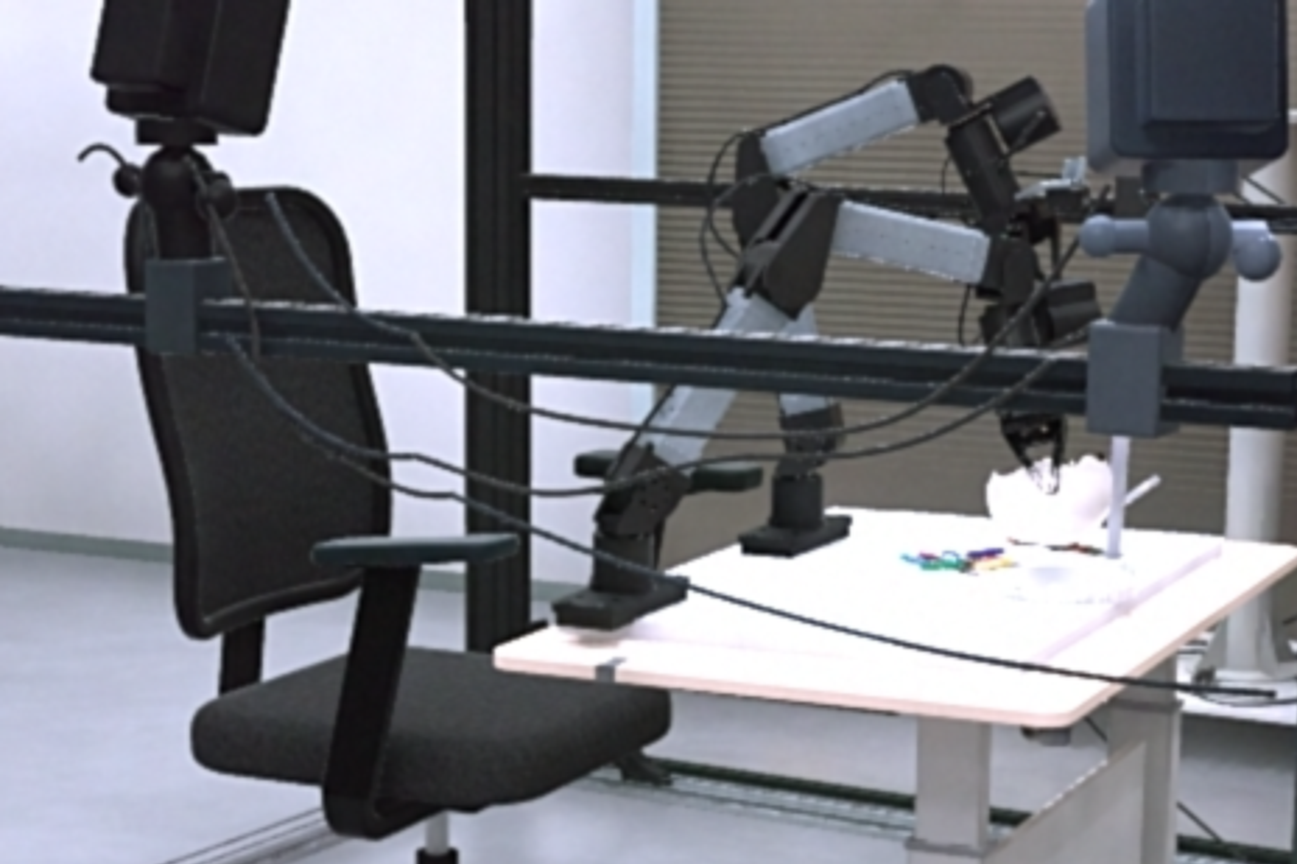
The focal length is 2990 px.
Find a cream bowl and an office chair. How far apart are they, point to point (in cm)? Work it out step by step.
Cream bowl: pixel (1030, 527), depth ≈ 316.8 cm
Office chair: pixel (247, 560), depth ≈ 367.7 cm
Gap in the image plane ≈ 90.9 cm
Depth gap = 367.7 − 316.8 = 50.9 cm
Distance = √(gap in the image plane² + depth gap²) = √(90.9² + 50.9²) = 104.2 cm
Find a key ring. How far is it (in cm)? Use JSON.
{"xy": [951, 557], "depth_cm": 340.1}
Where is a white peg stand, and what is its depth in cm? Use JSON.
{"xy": [1083, 585], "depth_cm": 318.2}
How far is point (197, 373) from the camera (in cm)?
360.2
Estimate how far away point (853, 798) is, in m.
4.676
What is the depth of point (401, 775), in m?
3.375
